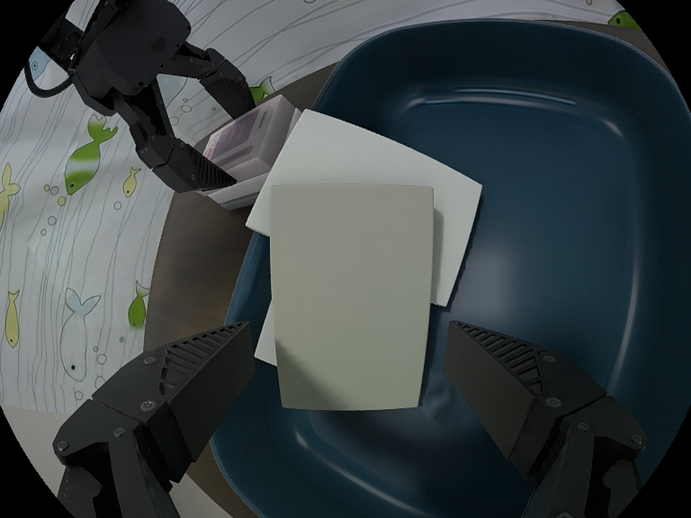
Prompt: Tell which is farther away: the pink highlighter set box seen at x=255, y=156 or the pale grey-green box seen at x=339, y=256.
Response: That would be the pink highlighter set box.

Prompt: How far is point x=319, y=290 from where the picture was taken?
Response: Depth: 118mm.

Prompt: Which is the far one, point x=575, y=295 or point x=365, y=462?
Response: Point x=365, y=462 is further away.

